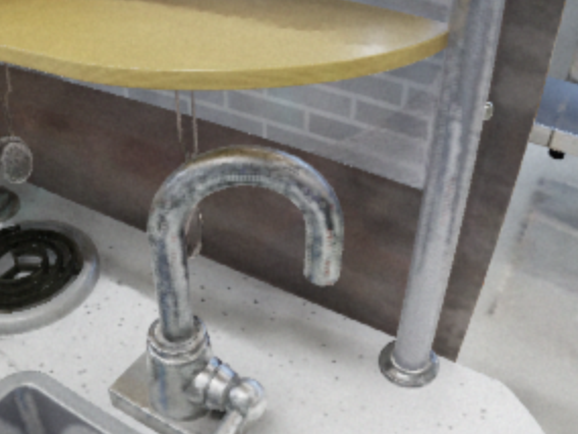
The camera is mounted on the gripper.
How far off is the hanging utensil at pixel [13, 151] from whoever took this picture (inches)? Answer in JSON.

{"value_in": 20.3}

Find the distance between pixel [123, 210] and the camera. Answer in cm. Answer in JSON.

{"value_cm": 56.9}

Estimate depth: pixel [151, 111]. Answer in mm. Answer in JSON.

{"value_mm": 486}

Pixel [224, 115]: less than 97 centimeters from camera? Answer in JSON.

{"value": true}

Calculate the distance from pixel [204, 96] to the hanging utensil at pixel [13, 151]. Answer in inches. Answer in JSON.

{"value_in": 7.9}

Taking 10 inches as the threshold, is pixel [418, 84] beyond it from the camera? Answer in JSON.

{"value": true}

